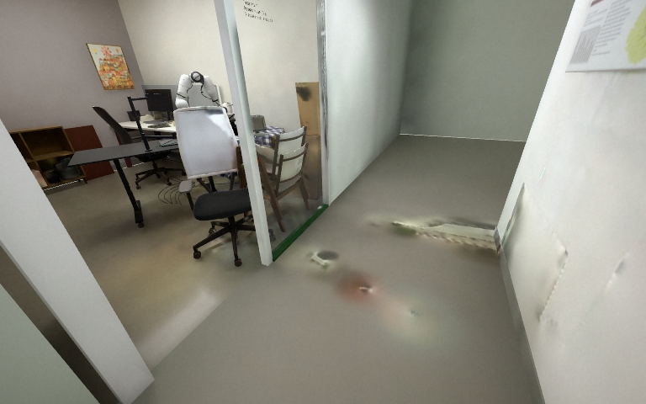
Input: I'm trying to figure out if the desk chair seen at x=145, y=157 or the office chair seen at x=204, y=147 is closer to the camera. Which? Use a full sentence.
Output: From the camera's viewpoint, the closer of the desk chair seen at x=145, y=157 and the office chair seen at x=204, y=147 is the office chair.
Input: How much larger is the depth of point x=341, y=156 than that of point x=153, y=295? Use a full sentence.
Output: Along the optical axis, point x=341, y=156 is offset behind point x=153, y=295 by 4.1 feet.
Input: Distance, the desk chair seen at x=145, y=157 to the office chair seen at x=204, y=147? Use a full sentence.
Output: The real-world distance between the desk chair seen at x=145, y=157 and the office chair seen at x=204, y=147 is approximately 6.1 feet.
